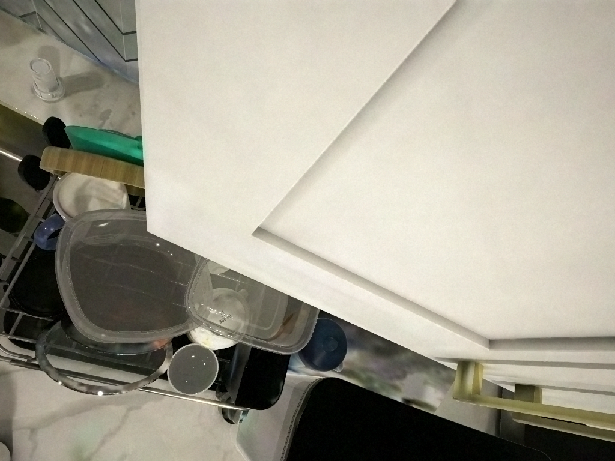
Q1. Give me the depth of the round translucent container at (199, 359). Tell me briefly.
A1. Its depth is about 48.4 cm.

Q2. Calculate the distance from the round translucent container at (199, 359) to point (218, 337). Tell me briefly.
A2. The distance is about 5.7 cm.

Q3. Estimate depth: point (218, 337). Tell me briefly.
A3. Looks like 45.7 cm.

Q4. How far into the scene is point (42, 287), counting from the camera? Tell me briefly.
A4. Approximately 46.6 cm.

Q5. What's the distance from my viewpoint to point (557, 410)? Tell me briefly.
A5. It's 20.3 cm away.

Q6. Checking: how far is point (552, 271) from my camera right now? Tell me briefly.
A6. 14.0 cm.

Q7. How much is the distance from point (42, 287) to point (220, 367)? Tell me briefly.
A7. Best guess: 27.6 cm.

Q8. Compute the depth of point (501, 271) in camera coordinates. Tell me briefly.
A8. Depth: 15.3 cm.

